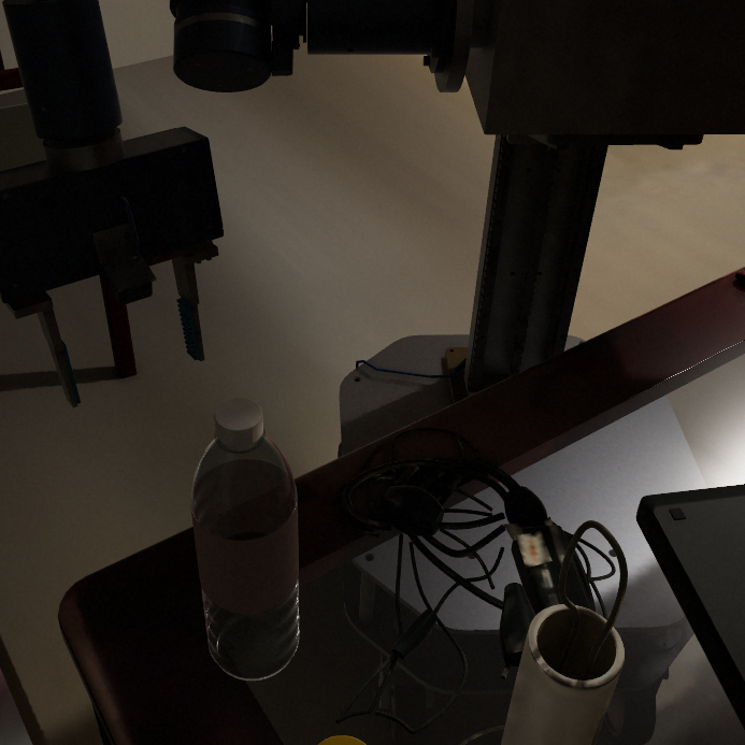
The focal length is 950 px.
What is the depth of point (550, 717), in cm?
51.8
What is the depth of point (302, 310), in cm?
237.1
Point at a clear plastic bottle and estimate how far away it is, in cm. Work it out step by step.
Location: (241, 545)
Opposite edges: (197, 560), (298, 549)
Size in pixels = √((298 − 197)² + (560 − 549)²) = 102 px
Actual size ≈ 6.9 cm
Distance = focal length × actual size ÷ size in pixels = 950 × 6.9 ÷ 102 = 64.3 cm
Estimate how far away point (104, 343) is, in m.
2.26
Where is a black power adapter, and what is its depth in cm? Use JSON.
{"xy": [528, 549], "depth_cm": 78.0}
